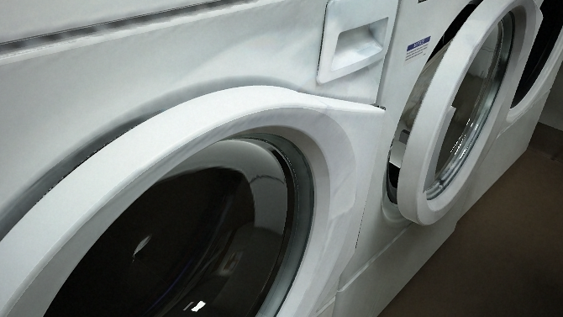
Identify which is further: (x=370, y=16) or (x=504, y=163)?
(x=504, y=163)

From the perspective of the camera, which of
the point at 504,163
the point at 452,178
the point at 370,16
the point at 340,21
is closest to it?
the point at 340,21

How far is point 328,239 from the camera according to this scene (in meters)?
0.698

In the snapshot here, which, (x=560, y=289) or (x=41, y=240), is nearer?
(x=41, y=240)

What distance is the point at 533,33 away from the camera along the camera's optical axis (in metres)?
1.074

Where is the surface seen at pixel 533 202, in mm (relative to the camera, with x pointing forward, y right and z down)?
(1800, 896, 155)

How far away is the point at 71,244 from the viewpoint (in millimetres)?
345

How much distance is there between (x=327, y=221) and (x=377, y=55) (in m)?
0.224

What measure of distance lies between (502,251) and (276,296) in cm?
109.1

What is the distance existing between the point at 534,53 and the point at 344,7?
1.434m

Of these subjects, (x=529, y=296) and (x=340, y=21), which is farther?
(x=529, y=296)

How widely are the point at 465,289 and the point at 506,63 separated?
0.645 meters

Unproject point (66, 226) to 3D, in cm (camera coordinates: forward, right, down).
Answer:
(34.1, -14.2, 4.5)

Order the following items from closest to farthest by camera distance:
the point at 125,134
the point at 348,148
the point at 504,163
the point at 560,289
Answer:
the point at 125,134 → the point at 348,148 → the point at 560,289 → the point at 504,163

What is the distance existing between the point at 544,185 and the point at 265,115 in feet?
5.782

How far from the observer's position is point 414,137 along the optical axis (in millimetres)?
807

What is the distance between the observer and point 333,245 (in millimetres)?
714

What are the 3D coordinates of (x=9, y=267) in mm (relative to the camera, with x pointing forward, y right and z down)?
(334, -175, 70)

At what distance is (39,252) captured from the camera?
1.099 feet

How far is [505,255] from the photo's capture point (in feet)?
5.071

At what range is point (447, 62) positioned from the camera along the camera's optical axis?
2.579 feet

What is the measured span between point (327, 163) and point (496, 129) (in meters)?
0.748

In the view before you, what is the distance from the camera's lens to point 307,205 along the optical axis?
663mm
